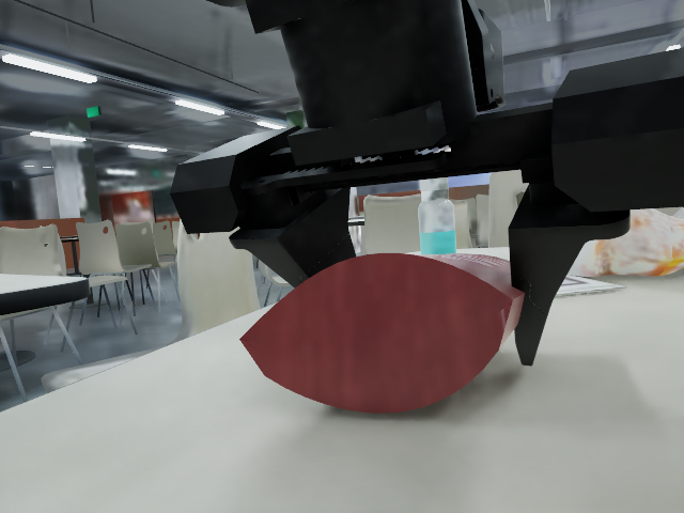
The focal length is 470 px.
Measured from the camera, the spot at pixel <280, 328> is 0.160 m away.
Measured from the camera, the flat white rectangular packet at <584, 283> is 0.323 m away.
Measured from the camera, the red cardboard box at <336, 346> is 0.158 m away.
Measured from the camera, the small sanitizer bottle at <442, 221> is 0.474 m away.
Measured from the camera, the spot at pixel <576, 106> is 0.113 m away.
Measured from the camera, the spot at pixel <67, 371> is 1.229 m away.
